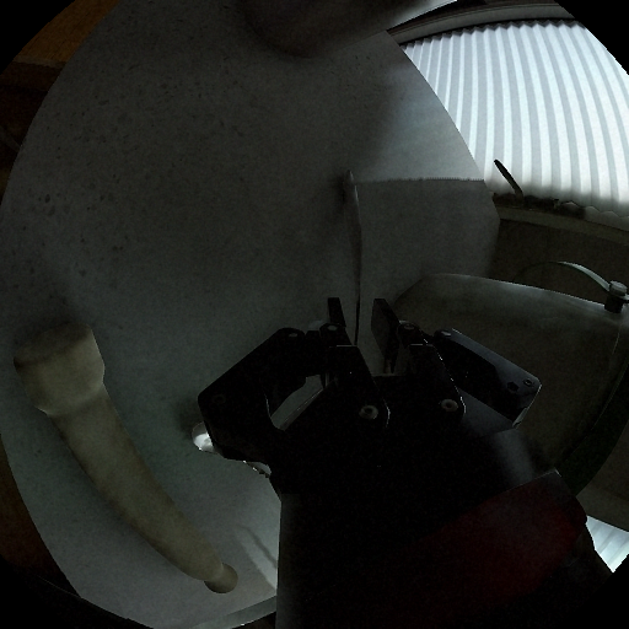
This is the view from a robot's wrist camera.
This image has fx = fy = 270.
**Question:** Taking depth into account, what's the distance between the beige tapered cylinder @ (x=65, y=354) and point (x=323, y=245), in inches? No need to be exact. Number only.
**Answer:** 6

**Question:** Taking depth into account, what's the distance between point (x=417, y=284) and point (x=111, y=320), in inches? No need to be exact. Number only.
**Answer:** 10

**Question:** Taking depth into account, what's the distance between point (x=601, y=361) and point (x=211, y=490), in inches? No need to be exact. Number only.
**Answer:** 11

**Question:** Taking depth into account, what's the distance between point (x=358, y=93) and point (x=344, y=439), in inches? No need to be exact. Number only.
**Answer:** 9

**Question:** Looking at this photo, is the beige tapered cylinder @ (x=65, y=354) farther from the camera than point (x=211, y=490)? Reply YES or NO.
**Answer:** NO.

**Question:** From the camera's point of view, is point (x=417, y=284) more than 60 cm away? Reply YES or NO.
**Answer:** NO.

